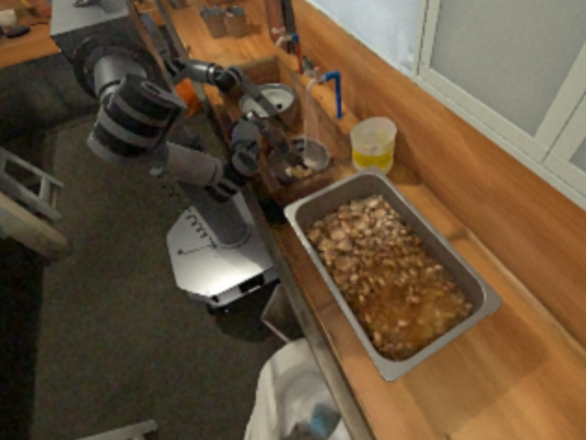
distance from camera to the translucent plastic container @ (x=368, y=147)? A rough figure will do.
approx. 40 inches
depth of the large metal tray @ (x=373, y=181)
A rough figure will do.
approx. 38 inches
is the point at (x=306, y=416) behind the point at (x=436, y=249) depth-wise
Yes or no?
yes
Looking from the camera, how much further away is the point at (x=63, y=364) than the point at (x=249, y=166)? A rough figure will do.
approx. 39 inches
